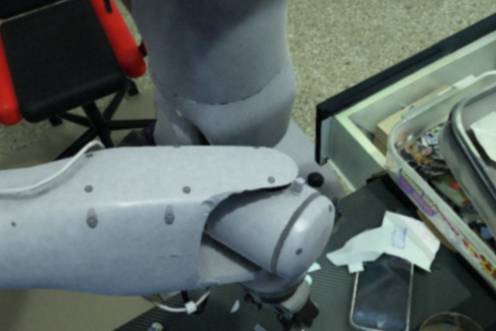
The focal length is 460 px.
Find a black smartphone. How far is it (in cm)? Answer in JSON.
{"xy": [372, 287], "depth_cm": 62.5}
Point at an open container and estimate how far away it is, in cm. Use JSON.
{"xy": [473, 179], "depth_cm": 56.9}
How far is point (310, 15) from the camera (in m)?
2.229
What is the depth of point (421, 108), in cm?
67.1
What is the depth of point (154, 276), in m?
0.334
